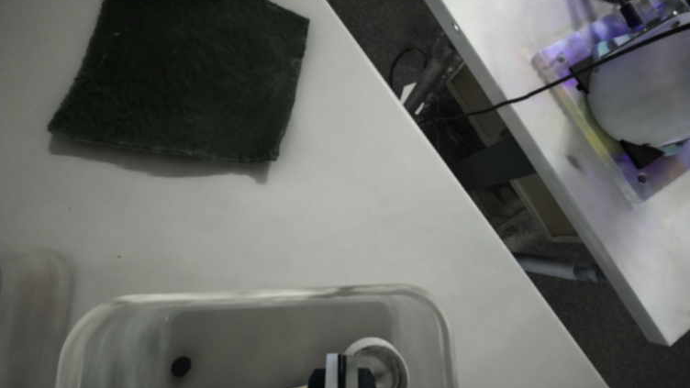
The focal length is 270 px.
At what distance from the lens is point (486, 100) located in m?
0.614

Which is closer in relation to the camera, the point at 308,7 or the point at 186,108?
the point at 186,108

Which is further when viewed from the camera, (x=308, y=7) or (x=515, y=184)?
(x=515, y=184)

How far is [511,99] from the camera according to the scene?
36.8 cm

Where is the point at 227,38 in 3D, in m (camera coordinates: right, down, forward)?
(-0.079, -0.104, 0.177)

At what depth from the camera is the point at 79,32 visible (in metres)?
0.189

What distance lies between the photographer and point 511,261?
0.630ft

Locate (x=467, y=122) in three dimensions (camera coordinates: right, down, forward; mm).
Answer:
(450, -264, 983)

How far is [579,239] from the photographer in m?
0.594

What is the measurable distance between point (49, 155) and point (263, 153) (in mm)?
140

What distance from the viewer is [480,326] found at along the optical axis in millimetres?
183

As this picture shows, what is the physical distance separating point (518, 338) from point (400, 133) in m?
0.165

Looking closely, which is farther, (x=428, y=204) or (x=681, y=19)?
(x=681, y=19)

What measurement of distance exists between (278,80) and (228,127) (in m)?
0.049

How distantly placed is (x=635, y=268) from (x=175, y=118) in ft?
1.829

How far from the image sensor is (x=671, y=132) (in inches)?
13.32

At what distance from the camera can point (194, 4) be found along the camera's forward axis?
0.574ft
